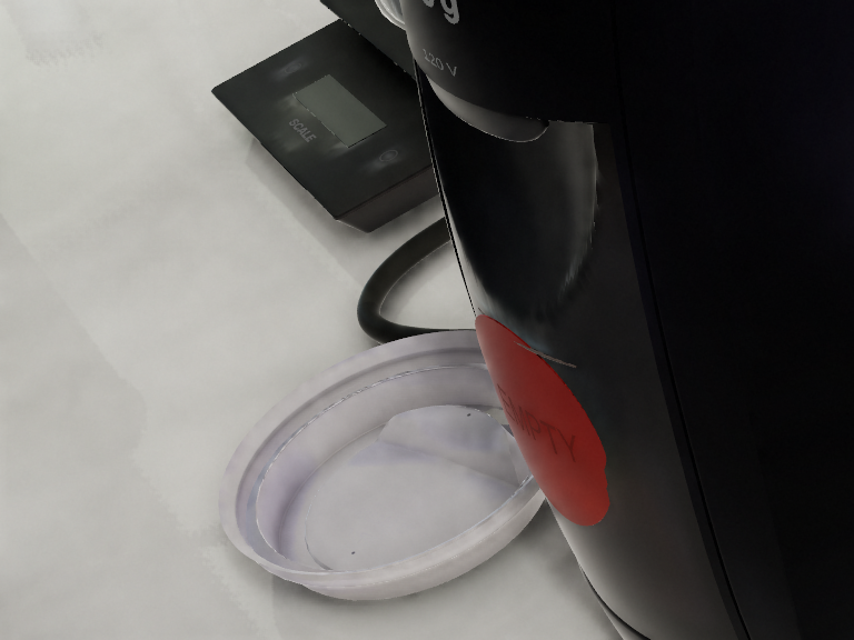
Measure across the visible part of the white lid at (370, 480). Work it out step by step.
True size ≈ 7.6 cm
Opposite edges: (230, 539), (505, 424)
Size in pixels = sqrt((505 - 230)^2 + (539 - 424)^2) = 298 px
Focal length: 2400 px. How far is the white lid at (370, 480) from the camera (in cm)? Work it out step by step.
Depth = focal length * true size / size in pixels = 2400 * 7.6 / 298 = 61.2 cm
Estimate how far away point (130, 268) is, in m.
0.768
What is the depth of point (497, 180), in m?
0.484
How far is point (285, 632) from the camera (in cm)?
59.3
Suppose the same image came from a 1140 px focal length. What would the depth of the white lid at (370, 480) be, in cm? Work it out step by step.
Depth = focal length * true size / size in pixels = 1140 * 7.6 / 298 = 29.1 cm
